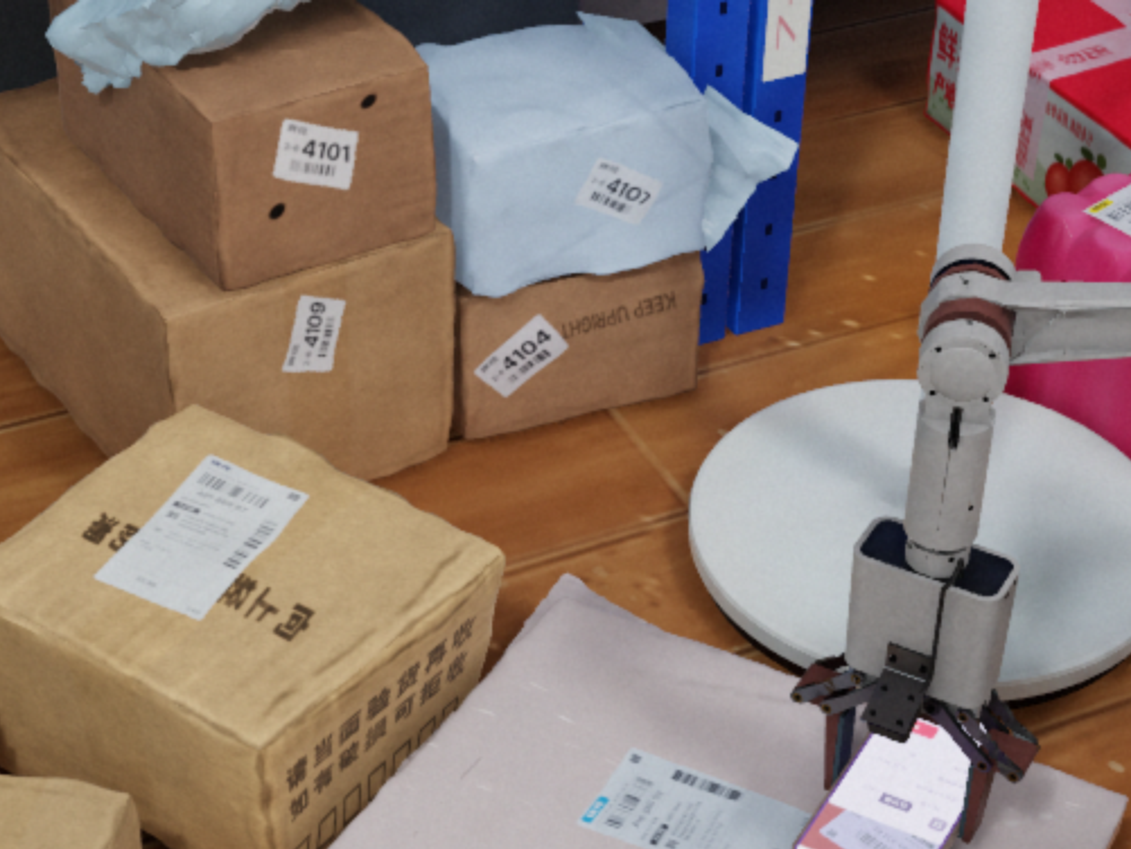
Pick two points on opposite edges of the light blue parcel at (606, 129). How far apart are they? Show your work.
Real size ≈ 19.9 cm
Opposite edges: (583, 13), (635, 268)
Size in the image = √((635 - 583)² + (268 - 13)²) = 260 px
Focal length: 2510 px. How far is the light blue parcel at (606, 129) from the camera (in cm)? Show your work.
Distance = focal length × real size / size in the image = 2510 × 19.9 / 260 = 192.1 cm
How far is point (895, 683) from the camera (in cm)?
138.9
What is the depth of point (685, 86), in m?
1.798
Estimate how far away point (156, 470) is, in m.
1.585
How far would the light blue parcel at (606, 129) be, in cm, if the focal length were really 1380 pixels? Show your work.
Distance = focal length × real size / size in the image = 1380 × 19.9 / 260 = 105.6 cm
